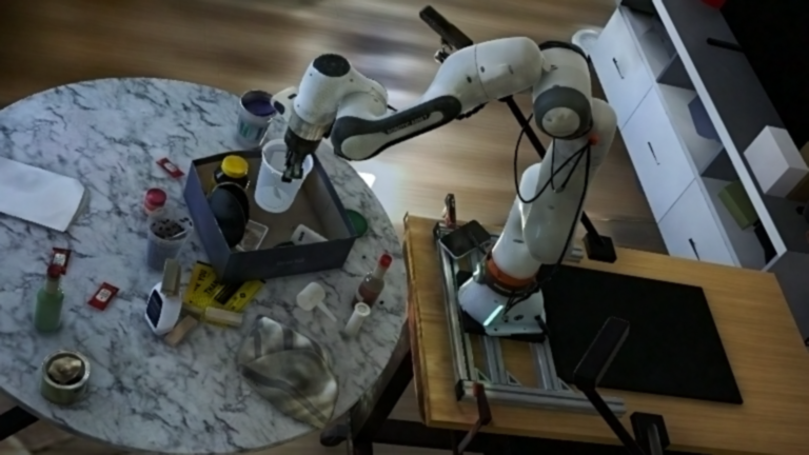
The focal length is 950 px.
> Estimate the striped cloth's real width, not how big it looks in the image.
0.15 meters.
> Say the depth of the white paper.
2.06 meters.
